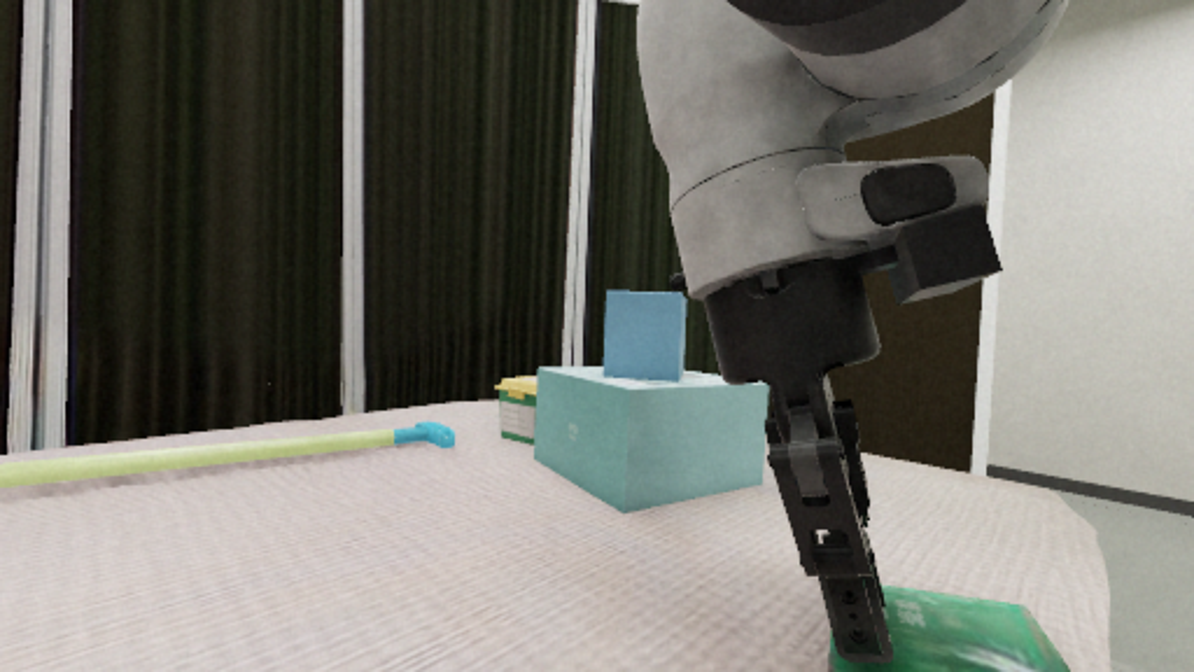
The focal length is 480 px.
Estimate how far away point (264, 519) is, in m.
0.332
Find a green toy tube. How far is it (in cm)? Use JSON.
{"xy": [103, 465], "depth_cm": 37.7}
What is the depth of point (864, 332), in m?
0.212
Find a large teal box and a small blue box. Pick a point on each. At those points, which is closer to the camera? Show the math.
Large teal box: pixel (626, 435), depth: about 36.9 cm
Small blue box: pixel (637, 320), depth: about 43.4 cm
Comparison: 36.9 < 43.4
Answer: large teal box
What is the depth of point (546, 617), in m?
0.236
